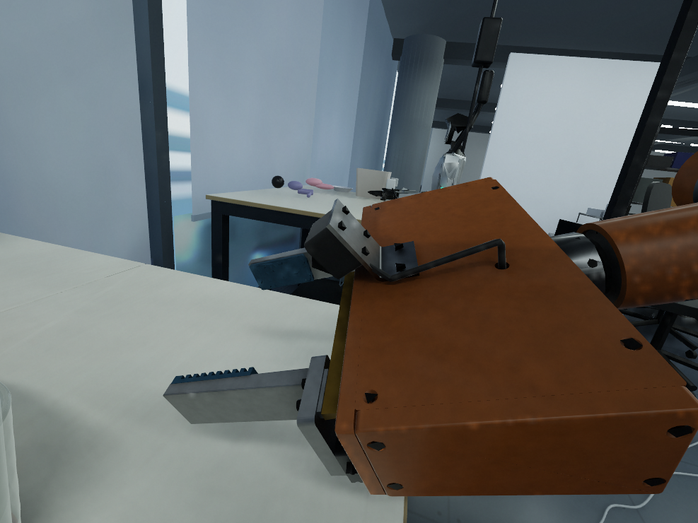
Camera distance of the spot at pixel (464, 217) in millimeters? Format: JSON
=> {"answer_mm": 163}
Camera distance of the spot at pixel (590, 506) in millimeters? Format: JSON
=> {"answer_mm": 996}
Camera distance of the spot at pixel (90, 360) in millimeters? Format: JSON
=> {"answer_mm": 250}
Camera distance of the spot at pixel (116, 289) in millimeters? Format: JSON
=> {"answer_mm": 369}
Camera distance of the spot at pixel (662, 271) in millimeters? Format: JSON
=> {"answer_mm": 116}
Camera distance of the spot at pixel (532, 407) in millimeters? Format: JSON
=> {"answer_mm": 77}
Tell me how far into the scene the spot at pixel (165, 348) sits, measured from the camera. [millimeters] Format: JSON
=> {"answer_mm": 276}
